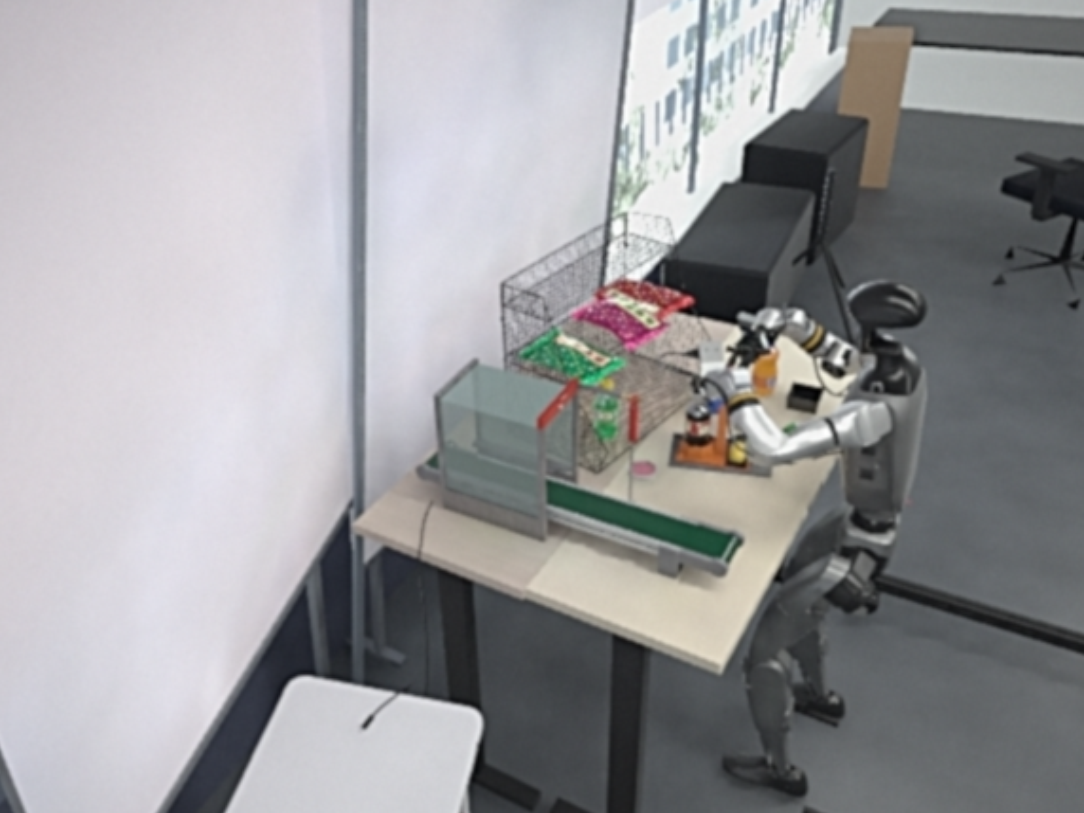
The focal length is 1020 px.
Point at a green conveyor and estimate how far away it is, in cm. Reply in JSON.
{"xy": [607, 510], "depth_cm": 209.7}
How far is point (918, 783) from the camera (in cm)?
248.7
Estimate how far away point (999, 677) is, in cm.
273.6
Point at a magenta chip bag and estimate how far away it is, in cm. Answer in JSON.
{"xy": [635, 326], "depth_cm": 238.6}
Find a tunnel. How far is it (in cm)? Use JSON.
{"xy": [476, 438], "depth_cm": 210.0}
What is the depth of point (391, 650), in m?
2.940
